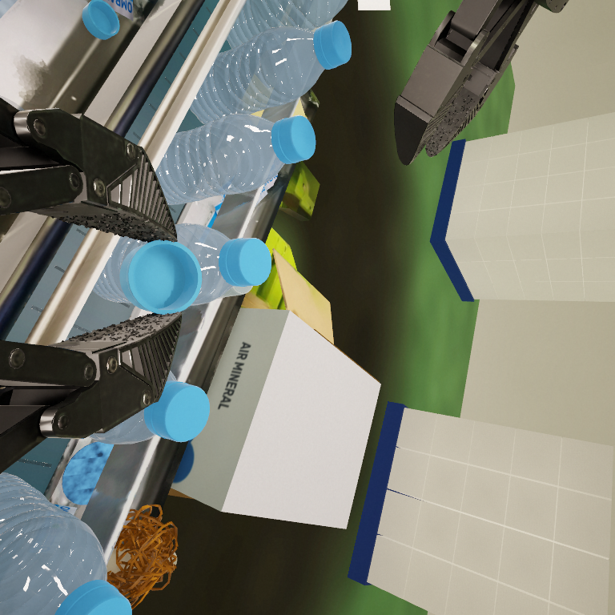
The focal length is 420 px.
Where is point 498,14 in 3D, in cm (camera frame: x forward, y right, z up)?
(25.4, 11.7, 17.9)

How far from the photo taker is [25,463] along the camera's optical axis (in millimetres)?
339

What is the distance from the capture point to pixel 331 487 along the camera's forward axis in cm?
65.5

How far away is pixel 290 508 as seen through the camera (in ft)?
1.877

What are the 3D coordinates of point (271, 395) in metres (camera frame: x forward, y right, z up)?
(0.532, -0.047, -0.113)

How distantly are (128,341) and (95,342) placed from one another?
0.034 feet

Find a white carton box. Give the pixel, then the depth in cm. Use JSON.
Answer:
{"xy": [271, 465], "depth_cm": 53.8}

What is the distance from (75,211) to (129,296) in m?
0.059

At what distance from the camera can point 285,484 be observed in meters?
0.562

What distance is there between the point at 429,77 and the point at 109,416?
0.261 metres

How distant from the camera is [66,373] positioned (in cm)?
10.7

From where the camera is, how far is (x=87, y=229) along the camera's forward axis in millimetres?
373

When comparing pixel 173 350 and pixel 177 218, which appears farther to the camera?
pixel 177 218

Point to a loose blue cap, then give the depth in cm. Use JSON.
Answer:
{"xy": [159, 271], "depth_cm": 19.8}

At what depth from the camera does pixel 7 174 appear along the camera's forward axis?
90 millimetres

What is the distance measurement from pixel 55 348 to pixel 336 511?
0.660m

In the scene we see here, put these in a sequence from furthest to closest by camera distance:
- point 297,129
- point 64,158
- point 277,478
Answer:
point 277,478 → point 297,129 → point 64,158

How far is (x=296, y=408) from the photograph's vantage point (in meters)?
0.576

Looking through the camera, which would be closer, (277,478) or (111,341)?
(111,341)
